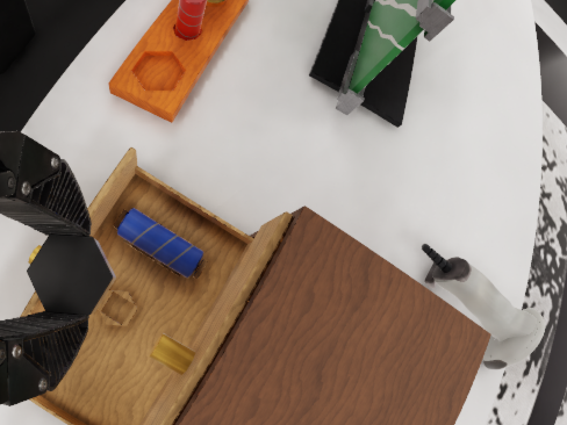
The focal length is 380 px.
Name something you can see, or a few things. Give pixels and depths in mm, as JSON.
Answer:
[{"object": "blue striped cylinder", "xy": [172, 249], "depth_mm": 262}, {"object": "orange wooden block", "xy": [169, 60], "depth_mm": 317}, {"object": "black hexagon", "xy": [83, 288], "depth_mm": 163}, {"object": "barcode scanner", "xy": [506, 350], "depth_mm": 339}]

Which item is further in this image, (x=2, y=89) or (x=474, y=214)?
(x=2, y=89)

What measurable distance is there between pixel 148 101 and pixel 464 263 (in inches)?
12.87

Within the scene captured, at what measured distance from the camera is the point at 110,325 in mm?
257

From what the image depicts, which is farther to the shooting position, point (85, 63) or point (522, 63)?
point (522, 63)

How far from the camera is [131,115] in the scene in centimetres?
30.7

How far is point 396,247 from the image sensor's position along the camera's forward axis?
373 millimetres

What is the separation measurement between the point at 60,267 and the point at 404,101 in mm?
378

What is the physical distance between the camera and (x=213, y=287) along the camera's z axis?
29.0 cm

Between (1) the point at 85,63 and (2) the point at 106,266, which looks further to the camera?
(1) the point at 85,63

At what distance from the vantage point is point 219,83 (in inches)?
13.45

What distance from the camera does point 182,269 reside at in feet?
0.871

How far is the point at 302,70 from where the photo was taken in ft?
1.237

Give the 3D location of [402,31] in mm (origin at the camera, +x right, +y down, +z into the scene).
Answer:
(99, -140, 267)

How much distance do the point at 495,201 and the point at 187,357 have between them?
1.386 ft

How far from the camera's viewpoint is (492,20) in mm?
551

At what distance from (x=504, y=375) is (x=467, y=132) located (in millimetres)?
1443

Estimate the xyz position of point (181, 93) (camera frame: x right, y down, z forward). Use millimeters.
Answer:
(-86, -104, 307)
